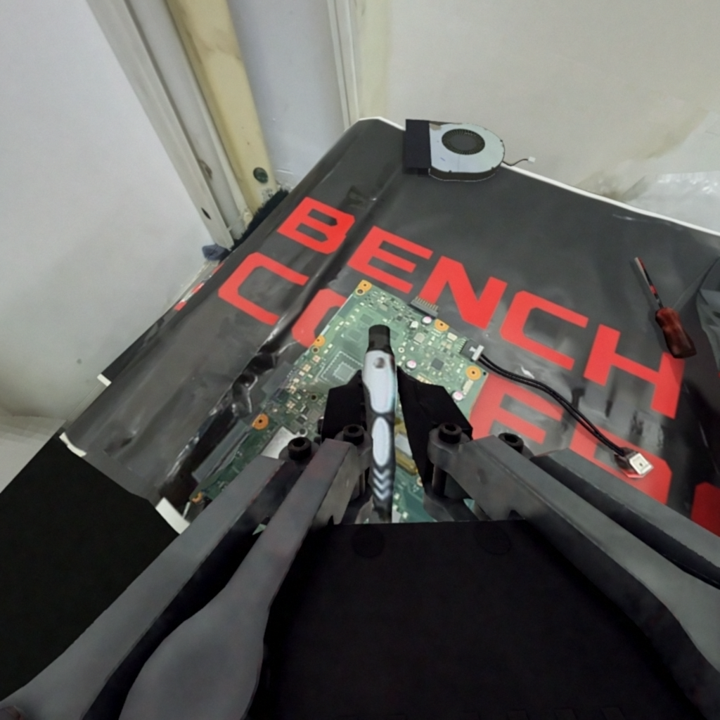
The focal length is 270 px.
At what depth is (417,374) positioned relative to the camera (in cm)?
18.2

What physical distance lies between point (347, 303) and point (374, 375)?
3.89 inches

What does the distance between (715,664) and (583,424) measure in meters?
0.178

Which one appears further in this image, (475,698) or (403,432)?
(403,432)

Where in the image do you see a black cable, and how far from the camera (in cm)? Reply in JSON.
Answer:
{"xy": [626, 459], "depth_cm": 15.8}

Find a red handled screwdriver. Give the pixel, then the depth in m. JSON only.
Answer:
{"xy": [671, 322], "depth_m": 0.192}

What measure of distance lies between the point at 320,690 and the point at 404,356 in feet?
0.551

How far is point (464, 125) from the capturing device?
284 mm

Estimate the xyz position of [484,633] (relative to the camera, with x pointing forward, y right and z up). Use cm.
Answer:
(3.1, 1.5, -3.2)

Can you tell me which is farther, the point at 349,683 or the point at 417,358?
the point at 417,358

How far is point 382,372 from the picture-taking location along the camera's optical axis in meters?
0.120

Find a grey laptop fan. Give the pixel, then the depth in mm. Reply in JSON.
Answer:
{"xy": [479, 149], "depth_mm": 272}

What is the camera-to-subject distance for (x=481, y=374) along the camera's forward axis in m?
0.183

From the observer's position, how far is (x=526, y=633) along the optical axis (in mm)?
31

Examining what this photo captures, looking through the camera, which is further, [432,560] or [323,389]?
[323,389]

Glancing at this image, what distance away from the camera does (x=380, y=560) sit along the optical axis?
39 millimetres

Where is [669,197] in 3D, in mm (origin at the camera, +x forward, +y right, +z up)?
(253, 295, 155)

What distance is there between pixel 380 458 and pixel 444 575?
0.072m

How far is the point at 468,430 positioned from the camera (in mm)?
73

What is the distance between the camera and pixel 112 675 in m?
0.024
